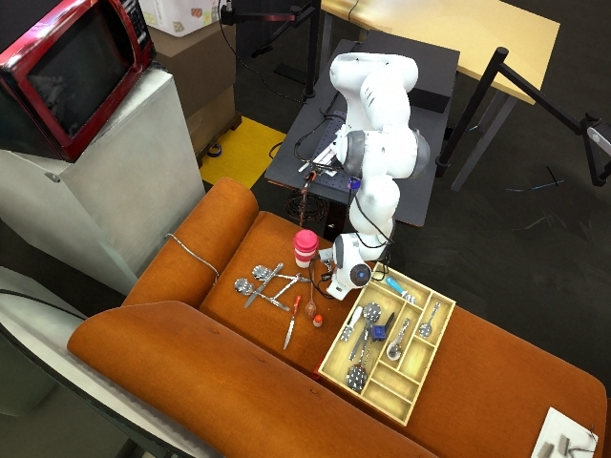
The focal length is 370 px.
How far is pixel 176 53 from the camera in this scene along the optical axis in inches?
63.18

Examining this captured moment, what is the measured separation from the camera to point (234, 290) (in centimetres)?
145.1

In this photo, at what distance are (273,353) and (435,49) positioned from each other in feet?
5.010

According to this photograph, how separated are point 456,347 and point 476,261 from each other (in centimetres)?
85.6

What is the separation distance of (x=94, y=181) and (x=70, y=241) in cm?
58.5

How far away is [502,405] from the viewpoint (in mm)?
1273

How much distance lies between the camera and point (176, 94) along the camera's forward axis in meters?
1.201

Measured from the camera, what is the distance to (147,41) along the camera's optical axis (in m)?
1.095

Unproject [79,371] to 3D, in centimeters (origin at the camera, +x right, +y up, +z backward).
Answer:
(-52.1, -32.9, -85.5)

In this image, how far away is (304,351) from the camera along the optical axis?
134.7 centimetres

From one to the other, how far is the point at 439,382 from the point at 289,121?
75.96 inches

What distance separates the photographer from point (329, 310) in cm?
142.3

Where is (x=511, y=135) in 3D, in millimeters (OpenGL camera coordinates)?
(1475, 674, -2657)

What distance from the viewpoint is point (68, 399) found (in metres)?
1.172

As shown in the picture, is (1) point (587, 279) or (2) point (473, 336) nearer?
(2) point (473, 336)

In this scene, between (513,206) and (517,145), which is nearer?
(513,206)

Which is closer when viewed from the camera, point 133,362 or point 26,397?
point 133,362
